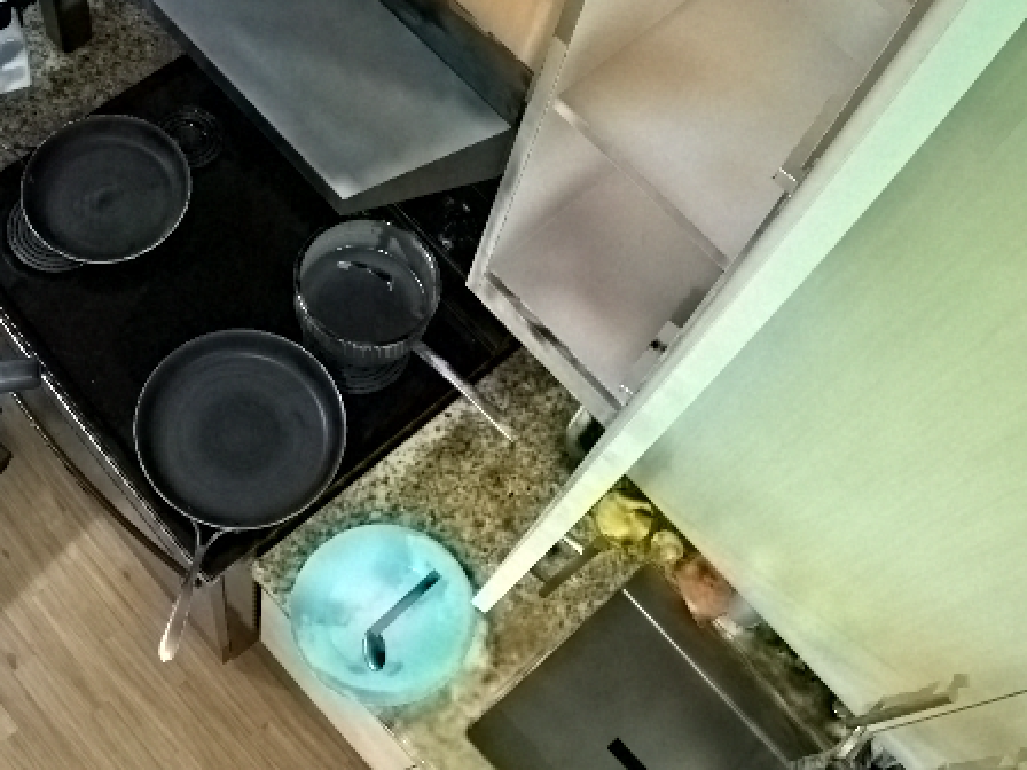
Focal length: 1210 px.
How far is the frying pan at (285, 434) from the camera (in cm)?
177.5
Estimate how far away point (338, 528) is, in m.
1.802
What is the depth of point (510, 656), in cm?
173.4
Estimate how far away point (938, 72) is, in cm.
36.8
